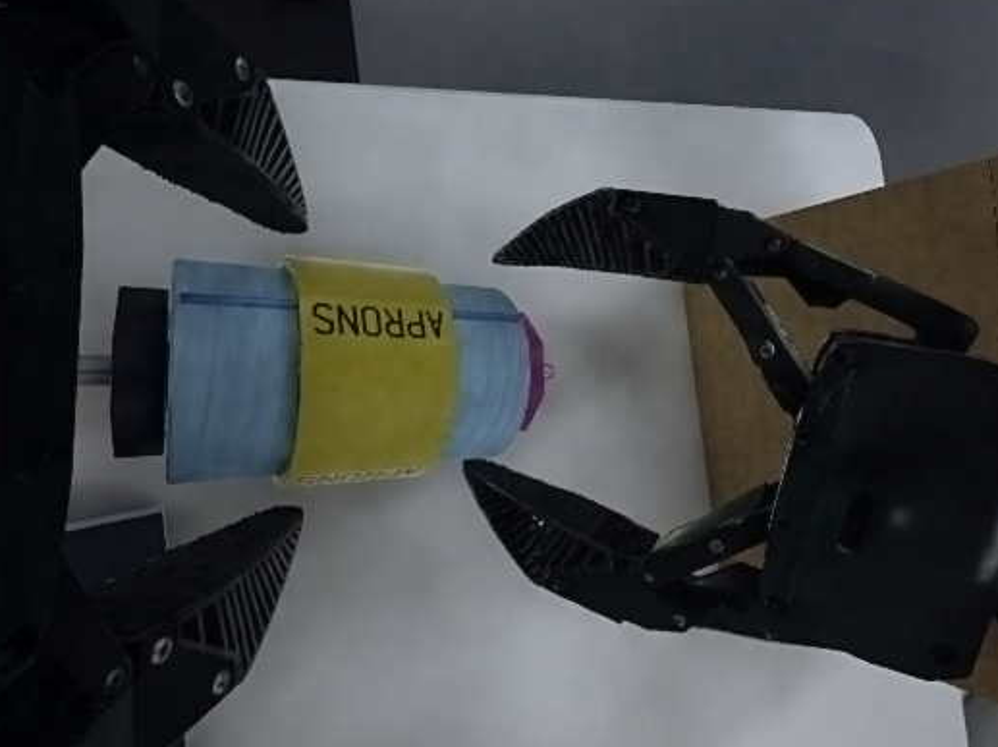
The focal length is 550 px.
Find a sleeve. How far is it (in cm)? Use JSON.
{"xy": [388, 375], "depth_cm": 16.4}
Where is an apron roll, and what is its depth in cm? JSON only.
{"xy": [242, 377], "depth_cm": 14.8}
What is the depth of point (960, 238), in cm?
21.9
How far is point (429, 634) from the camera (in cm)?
24.6
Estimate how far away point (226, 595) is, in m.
0.126
